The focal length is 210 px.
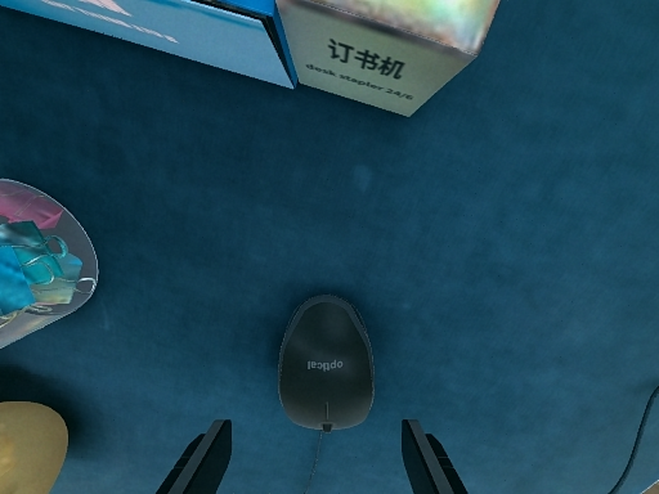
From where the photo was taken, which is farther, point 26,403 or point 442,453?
point 26,403

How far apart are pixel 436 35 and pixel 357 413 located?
0.186m

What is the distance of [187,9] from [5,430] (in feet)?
0.858

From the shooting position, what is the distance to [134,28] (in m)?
0.092

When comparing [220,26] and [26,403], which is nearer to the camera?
[220,26]

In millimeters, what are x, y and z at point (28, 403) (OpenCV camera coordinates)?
(-226, 118, 160)

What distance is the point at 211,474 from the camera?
88 mm

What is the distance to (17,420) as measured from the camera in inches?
5.65

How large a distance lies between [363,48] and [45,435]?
0.299 metres

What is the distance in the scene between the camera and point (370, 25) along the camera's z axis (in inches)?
2.43

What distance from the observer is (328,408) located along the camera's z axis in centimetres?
12.7

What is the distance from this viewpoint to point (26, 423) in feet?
0.475

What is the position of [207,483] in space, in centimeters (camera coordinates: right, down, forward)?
(-4.9, 9.5, 8.6)

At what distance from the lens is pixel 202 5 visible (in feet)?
0.213

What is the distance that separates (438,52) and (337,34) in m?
0.032

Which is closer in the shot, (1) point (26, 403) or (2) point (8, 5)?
(2) point (8, 5)

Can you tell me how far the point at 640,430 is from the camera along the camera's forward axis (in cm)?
15.2

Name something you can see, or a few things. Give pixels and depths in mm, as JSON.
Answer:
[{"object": "black mouse", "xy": [309, 350], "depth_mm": 123}, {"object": "mouse cable", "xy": [631, 463], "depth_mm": 149}]
